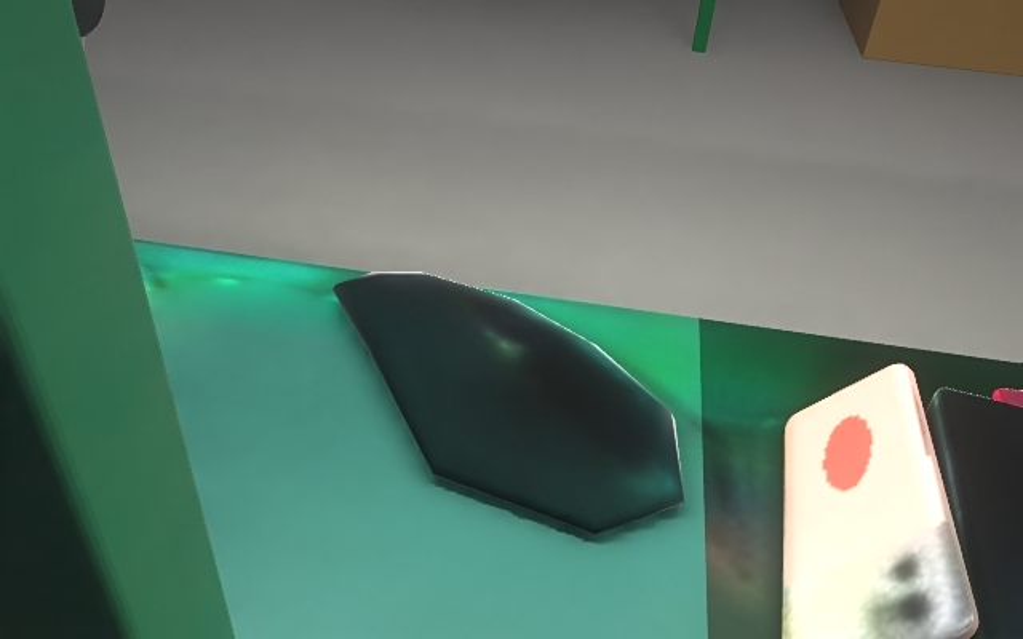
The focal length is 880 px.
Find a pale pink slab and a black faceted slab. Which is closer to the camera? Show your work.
Pale pink slab: at (862, 539), depth ≈ 42.6 cm
Black faceted slab: at (510, 433), depth ≈ 48.8 cm
Compare the depths: 42.6 < 48.8
Answer: pale pink slab
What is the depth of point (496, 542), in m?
0.459
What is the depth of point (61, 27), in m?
0.173
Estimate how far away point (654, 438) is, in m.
0.497
